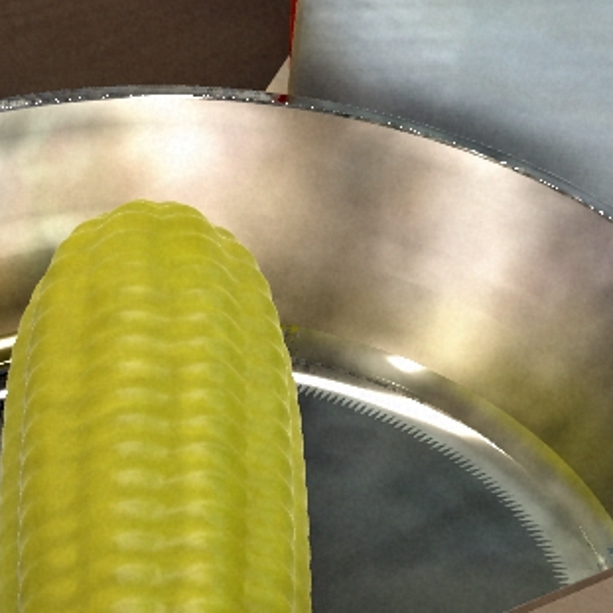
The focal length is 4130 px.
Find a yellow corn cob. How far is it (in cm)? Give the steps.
Position in the image: (154, 312)
Edges: (4, 406), (297, 406)
Apparent span = 297 - 4 = 293 px
Actual span ≈ 3.2 cm
Distance = focal length × actual span / apparent span = 4130 × 3.2 / 293 = 45.1 cm
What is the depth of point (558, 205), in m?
0.48
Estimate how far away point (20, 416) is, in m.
0.44
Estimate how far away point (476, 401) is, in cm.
48.1
